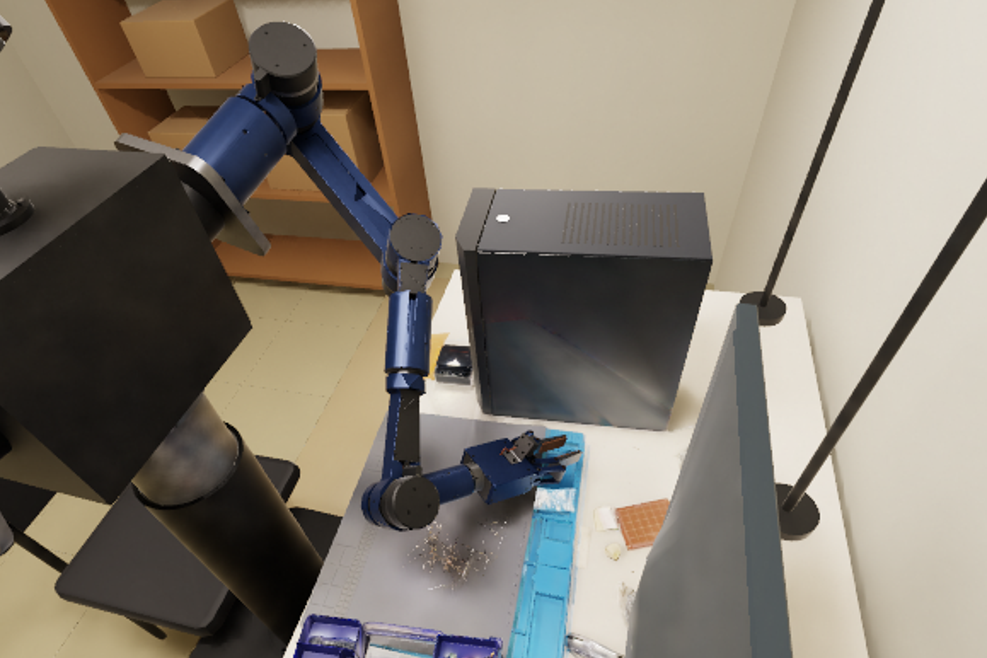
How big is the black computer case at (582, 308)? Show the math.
Physical size ≈ 38.9 cm
Endpoints: (580, 424), (585, 191)
Size in pixels = √((585 − 580)² + (424 − 191)²) = 233 px
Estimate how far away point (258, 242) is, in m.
0.75
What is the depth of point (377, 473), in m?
0.98
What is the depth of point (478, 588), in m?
0.82
